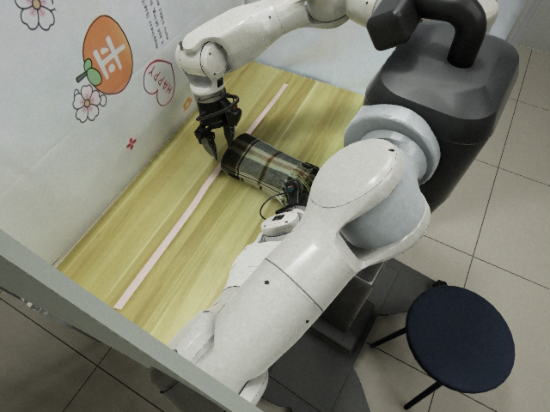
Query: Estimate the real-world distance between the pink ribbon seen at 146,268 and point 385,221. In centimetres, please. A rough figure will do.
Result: about 66 cm
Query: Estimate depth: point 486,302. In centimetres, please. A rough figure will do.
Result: about 113 cm
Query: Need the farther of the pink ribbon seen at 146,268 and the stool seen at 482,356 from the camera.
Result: the stool
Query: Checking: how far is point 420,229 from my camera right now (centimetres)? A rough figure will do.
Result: about 44 cm
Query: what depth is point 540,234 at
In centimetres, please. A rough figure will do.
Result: about 176 cm
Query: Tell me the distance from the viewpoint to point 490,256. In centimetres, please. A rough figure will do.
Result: about 171 cm
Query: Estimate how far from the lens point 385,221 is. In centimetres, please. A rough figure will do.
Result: about 42 cm
